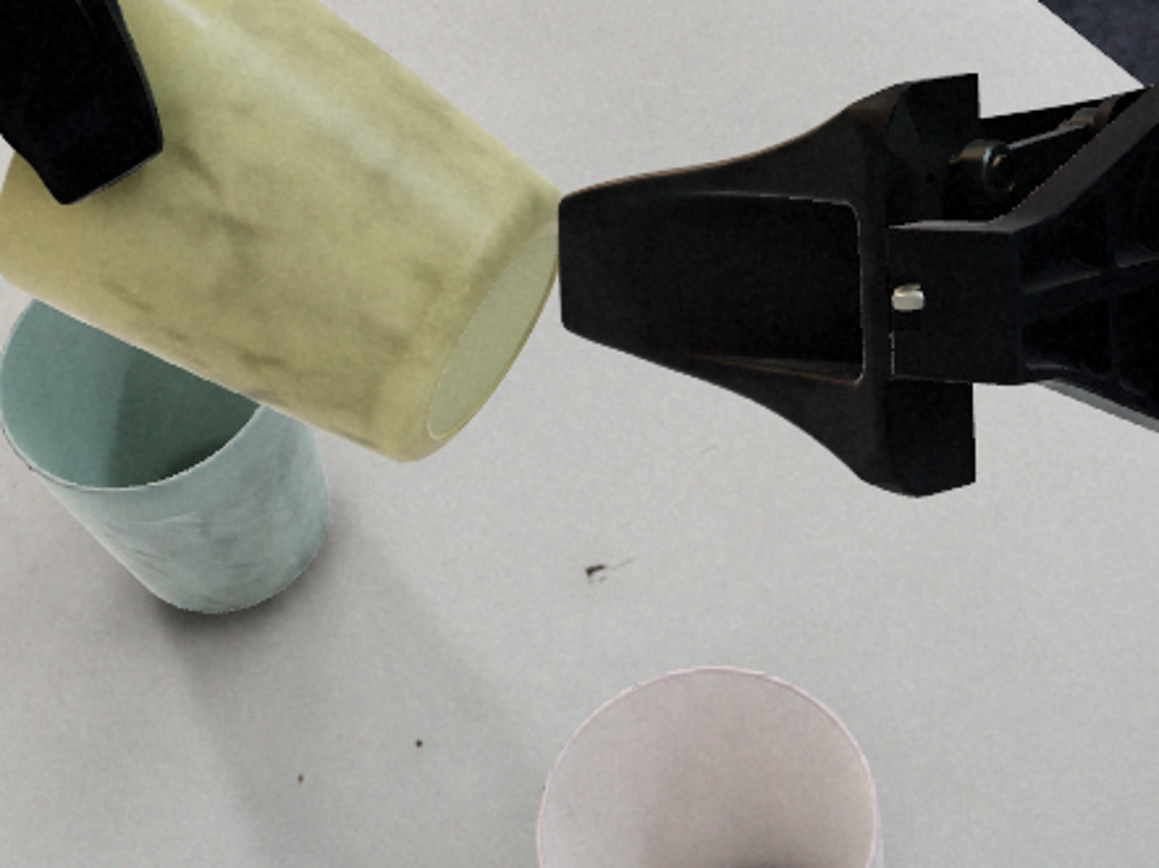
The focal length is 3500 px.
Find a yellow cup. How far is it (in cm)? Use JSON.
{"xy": [258, 221], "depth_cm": 60.1}
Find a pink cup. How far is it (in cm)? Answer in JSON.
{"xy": [701, 808], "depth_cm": 82.0}
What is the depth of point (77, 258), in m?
0.616
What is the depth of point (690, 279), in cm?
50.0
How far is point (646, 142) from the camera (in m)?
0.976
